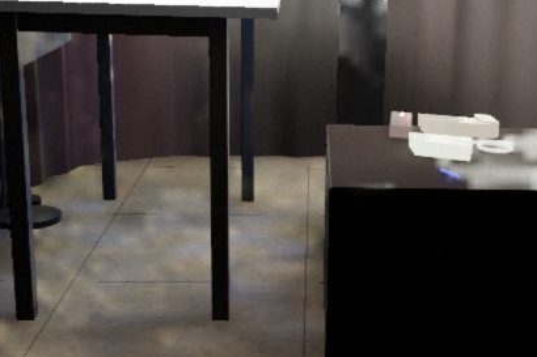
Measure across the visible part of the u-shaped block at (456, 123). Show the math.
Physical size ~ 21.1 cm
Endpoints: (417, 121), (499, 127)
Apparent size = sqrt((499 - 417)**2 + (127 - 121)**2) = 82 px
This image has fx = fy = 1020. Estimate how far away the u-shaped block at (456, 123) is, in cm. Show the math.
Depth = focal length * physical size / apparent size = 1020 * 21.1 / 82 = 262.5 cm
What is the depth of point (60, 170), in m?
3.590
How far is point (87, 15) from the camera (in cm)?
222.4
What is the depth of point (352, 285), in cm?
211.2
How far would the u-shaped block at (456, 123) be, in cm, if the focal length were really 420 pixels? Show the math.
Depth = focal length * physical size / apparent size = 420 * 21.1 / 82 = 108.1 cm
